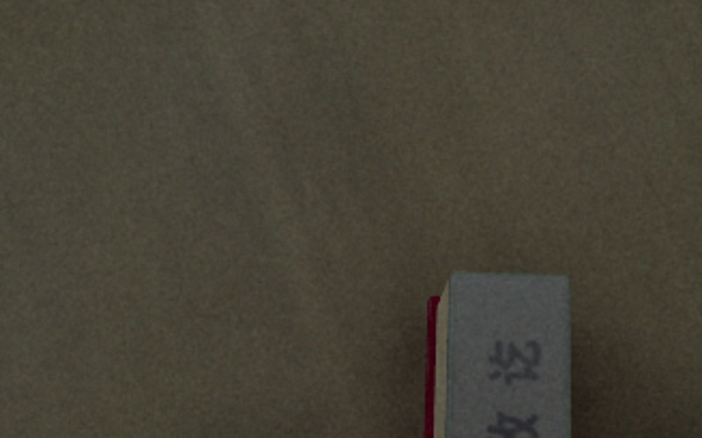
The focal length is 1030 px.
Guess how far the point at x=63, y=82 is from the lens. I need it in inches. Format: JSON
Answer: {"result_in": 7.4}
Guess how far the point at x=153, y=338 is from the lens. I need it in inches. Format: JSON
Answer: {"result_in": 7.0}
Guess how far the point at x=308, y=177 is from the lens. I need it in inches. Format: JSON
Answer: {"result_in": 7.1}
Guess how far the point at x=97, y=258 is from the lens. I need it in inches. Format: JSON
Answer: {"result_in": 7.1}
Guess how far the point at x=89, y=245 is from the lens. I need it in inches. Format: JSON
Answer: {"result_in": 7.1}
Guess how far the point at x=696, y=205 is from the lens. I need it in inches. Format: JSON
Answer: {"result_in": 6.9}
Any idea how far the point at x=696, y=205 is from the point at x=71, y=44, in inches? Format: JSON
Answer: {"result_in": 4.5}
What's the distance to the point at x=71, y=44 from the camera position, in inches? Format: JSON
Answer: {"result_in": 7.4}
